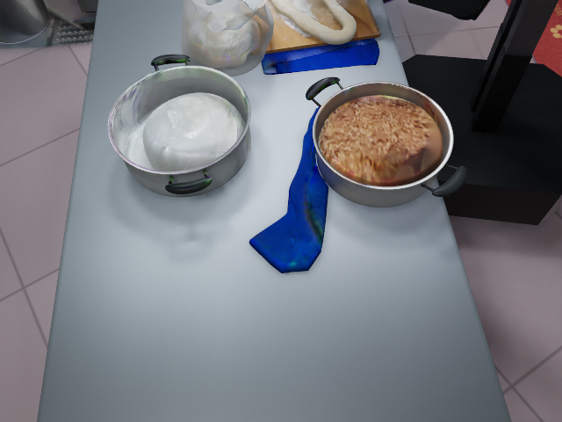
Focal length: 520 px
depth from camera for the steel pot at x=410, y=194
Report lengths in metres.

1.04 metres

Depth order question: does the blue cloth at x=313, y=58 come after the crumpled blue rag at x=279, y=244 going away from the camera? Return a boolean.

True

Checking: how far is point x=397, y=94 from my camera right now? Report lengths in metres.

1.15 metres

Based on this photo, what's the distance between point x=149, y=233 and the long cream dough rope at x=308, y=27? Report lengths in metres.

0.67 metres

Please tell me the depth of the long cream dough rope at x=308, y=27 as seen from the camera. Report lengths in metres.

1.32 metres

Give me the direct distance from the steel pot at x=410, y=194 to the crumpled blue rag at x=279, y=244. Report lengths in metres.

0.28 metres

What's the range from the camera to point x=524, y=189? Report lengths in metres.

1.72 metres

